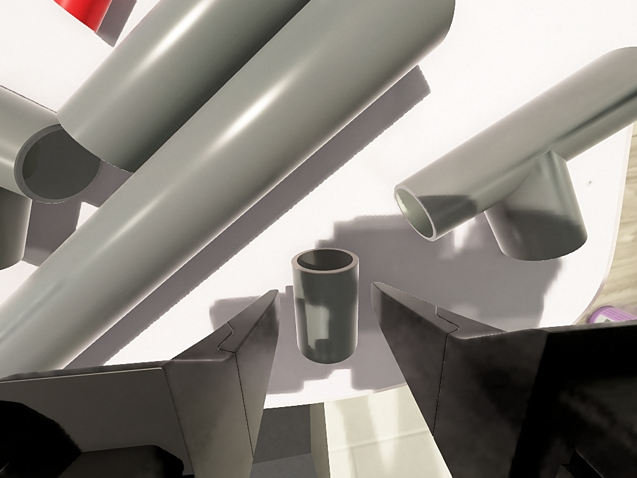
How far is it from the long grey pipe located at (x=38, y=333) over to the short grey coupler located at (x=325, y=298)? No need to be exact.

Just about 4 inches.

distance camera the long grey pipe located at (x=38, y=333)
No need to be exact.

3 inches.

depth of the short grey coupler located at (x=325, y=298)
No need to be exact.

It's about 4 inches away.

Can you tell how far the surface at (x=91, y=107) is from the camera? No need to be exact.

3 inches, roughly.

